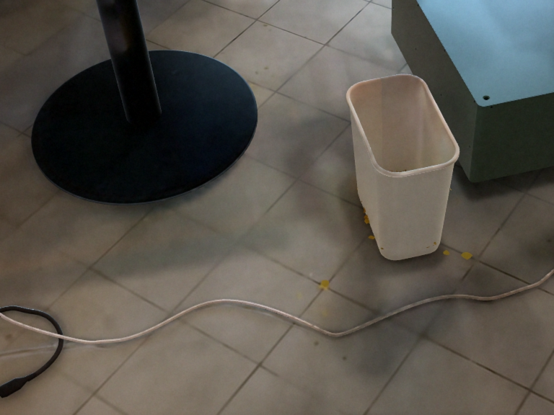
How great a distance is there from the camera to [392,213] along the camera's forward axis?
158.1 centimetres

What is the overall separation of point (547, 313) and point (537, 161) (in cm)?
30.8

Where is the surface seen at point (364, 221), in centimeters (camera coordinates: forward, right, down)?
(174.5, 16.6, 2.7)

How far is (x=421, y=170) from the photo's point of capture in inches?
58.89

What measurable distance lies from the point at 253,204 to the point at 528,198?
1.749 feet

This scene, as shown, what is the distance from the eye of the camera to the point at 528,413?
4.791 ft

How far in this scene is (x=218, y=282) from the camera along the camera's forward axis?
5.552 feet

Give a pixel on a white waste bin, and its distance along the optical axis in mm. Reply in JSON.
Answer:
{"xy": [420, 194], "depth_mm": 1549}

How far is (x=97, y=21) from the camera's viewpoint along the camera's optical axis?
2.295 m

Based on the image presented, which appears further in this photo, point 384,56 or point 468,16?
point 384,56

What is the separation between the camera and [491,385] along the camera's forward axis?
4.919ft

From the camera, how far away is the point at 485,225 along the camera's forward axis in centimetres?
173.7

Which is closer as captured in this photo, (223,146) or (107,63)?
(223,146)

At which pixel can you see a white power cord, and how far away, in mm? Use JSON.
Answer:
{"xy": [189, 309], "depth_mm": 1645}

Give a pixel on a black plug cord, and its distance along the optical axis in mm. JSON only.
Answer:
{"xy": [16, 385], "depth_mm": 1553}

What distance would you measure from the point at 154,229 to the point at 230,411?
442 mm

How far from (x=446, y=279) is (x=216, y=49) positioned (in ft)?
2.798

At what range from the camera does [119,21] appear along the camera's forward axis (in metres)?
1.774

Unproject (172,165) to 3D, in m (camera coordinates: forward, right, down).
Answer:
(1.887, -0.215, -0.086)

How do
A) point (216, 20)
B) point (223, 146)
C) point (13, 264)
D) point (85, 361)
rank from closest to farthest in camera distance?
1. point (85, 361)
2. point (13, 264)
3. point (223, 146)
4. point (216, 20)
